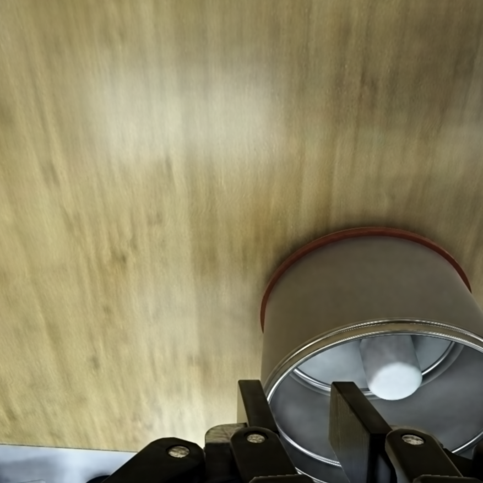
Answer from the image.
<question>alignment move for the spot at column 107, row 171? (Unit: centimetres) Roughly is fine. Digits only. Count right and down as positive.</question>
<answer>(-8, -8)</answer>
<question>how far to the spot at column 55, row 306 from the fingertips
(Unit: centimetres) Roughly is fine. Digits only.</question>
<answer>21</answer>
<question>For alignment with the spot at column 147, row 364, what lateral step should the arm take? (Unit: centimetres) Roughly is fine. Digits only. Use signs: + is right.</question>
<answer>-7</answer>
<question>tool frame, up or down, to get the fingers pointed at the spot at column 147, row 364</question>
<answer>down</answer>
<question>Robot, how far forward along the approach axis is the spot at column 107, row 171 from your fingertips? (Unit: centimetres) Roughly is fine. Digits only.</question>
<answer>12</answer>
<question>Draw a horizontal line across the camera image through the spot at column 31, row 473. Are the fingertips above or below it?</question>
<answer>above</answer>
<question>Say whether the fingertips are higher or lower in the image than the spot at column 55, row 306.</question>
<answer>lower</answer>
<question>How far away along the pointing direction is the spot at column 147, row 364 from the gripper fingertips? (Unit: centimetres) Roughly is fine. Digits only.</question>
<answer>18</answer>
